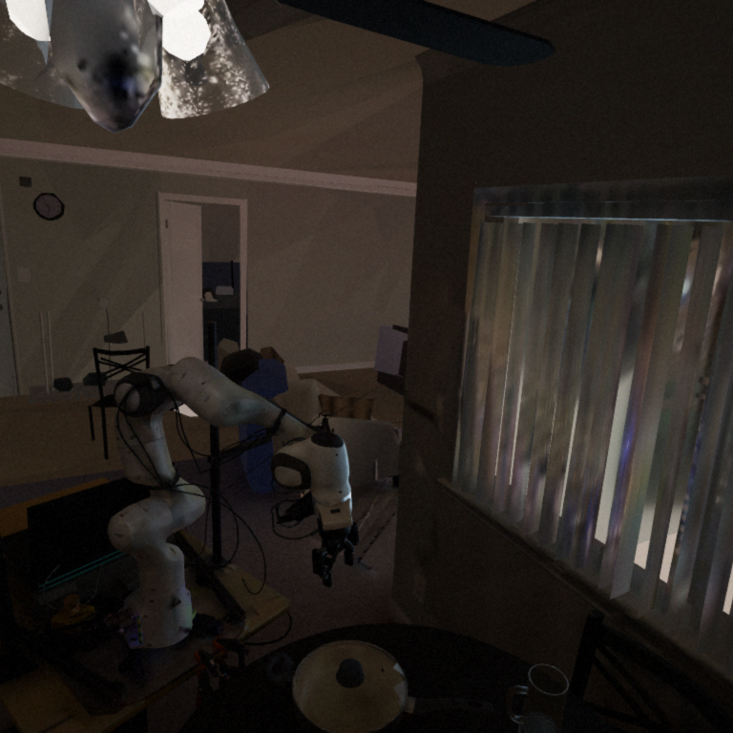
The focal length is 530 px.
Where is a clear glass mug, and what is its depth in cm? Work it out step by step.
Position in the image: (544, 701)
Edges: (506, 698), (565, 698)
Apparent span = 565 − 506 = 59 px
Real span ≈ 12.7 cm
Distance = focal length × real span / apparent span = 530 × 12.7 / 59 = 114.1 cm
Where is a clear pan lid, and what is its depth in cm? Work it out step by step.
Position in the image: (364, 683)
Edges: (292, 686), (407, 686)
Apparent span = 407 − 292 = 115 px
Real span ≈ 26.5 cm
Distance = focal length × real span / apparent span = 530 × 26.5 / 115 = 122.1 cm
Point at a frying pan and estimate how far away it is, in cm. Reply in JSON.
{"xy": [415, 705], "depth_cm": 121.2}
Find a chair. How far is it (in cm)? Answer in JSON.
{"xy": [587, 650], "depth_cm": 142.4}
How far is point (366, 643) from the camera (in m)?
1.36
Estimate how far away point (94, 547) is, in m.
1.59
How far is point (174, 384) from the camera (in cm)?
122.1
